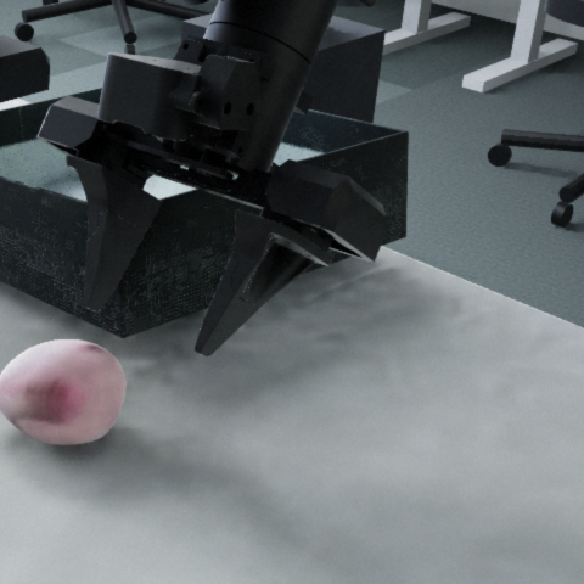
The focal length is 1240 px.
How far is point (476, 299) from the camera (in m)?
0.829
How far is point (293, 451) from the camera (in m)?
0.656
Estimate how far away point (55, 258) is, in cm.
72.1
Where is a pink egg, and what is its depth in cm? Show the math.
Position in the image: (66, 387)
Edge pixels: (60, 339), (60, 444)
Size in pixels = 444 − 339 = 105 px
True size ≈ 5.4 cm
Distance from the camera = focal length × true size / size in pixels = 1240 × 5.4 / 105 = 63.8 cm
